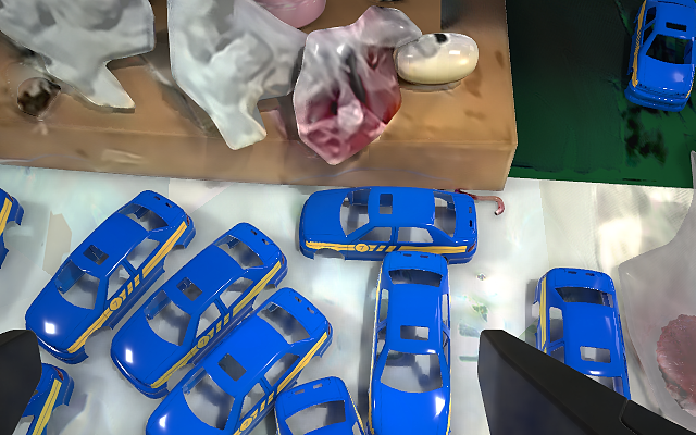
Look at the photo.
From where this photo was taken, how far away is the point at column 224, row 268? 38.7 cm
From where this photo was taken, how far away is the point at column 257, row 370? 35.0 cm
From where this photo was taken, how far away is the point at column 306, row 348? 36.8 cm
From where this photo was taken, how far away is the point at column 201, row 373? 38.0 cm
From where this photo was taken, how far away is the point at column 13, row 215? 44.7 cm
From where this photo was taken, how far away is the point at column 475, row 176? 45.1 cm
